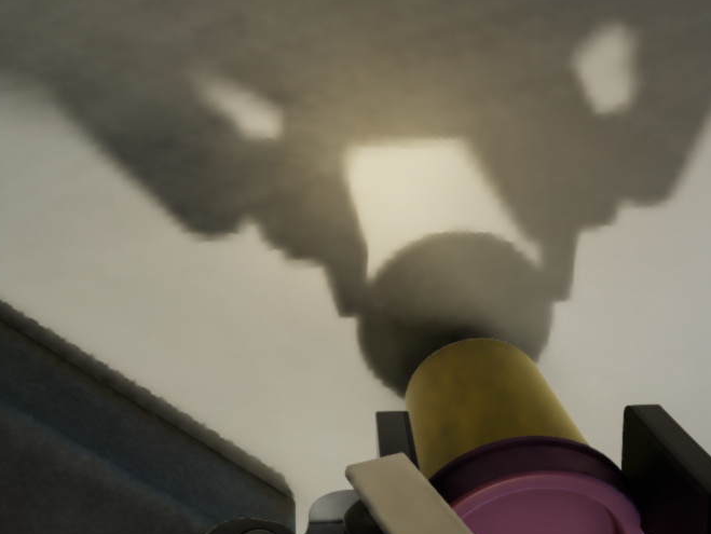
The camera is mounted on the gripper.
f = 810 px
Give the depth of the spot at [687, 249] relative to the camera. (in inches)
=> 8.0 in
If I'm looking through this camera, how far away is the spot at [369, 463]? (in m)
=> 0.119 m
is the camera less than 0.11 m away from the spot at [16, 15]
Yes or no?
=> no
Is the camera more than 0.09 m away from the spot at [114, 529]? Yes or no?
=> yes
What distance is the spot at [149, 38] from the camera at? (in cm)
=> 16.9 cm
